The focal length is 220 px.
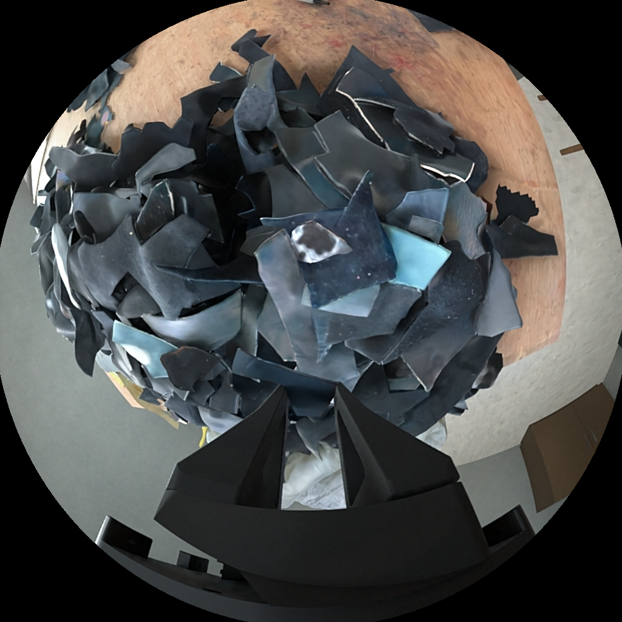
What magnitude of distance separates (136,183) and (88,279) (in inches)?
4.49

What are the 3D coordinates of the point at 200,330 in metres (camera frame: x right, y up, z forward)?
(-0.102, -0.018, 0.184)

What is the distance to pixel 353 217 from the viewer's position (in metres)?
0.091

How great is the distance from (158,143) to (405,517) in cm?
25.1

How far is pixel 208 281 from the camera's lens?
0.154 metres

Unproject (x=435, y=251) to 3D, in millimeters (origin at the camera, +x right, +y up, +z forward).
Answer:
(61, 30, 93)

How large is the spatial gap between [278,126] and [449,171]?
0.377 ft

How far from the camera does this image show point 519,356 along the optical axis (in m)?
0.189

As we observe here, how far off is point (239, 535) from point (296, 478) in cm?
41.3

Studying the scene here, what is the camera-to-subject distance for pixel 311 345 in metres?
0.150

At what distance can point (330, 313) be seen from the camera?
0.130m

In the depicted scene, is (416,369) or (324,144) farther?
(416,369)

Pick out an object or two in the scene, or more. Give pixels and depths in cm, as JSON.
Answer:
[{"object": "dark blue angled scrap", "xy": [316, 401], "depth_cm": 11.0}, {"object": "dark navy speckled scrap", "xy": [352, 270], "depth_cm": 10.8}, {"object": "slate blue scrap", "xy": [411, 217], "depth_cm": 9.0}, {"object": "light turquoise scrap", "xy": [410, 271], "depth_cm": 10.7}]

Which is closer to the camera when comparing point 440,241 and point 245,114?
point 245,114

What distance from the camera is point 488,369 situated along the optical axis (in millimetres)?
184

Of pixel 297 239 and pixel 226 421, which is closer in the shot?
pixel 297 239

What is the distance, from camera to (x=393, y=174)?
103mm

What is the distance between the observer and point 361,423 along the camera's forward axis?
0.208 feet
